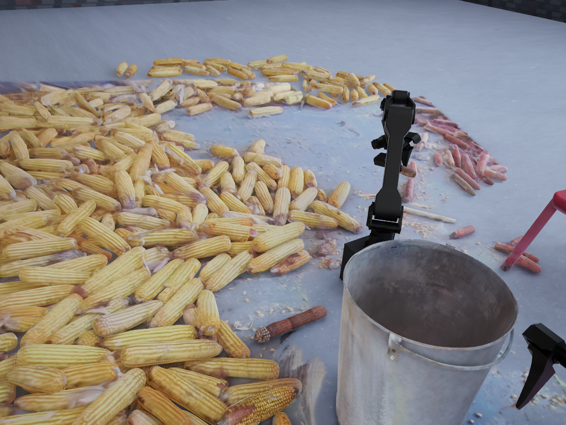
1. Compute the depth of the golden ear near x=246, y=369 in camera coordinates.
1080 mm.
2. For a two-finger grasp, how wide is the thick ear near x=136, y=356?
47 mm.
3. Not the pixel distance, the real one: how far is the golden ear near x=246, y=369 from the orange ear near x=171, y=413?
200 mm.
4. depth from camera for the orange ear near x=171, y=413
937 mm.
